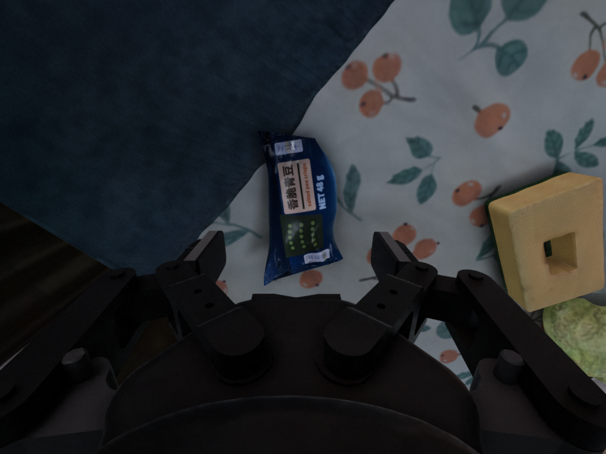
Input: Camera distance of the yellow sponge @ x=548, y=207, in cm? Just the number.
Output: 20.4
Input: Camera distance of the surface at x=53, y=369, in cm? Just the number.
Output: 6.2
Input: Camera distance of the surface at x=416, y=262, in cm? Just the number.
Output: 11.1
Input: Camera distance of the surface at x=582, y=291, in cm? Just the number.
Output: 23.4
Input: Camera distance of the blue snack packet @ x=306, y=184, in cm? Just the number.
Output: 20.2
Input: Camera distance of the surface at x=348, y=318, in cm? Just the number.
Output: 6.7
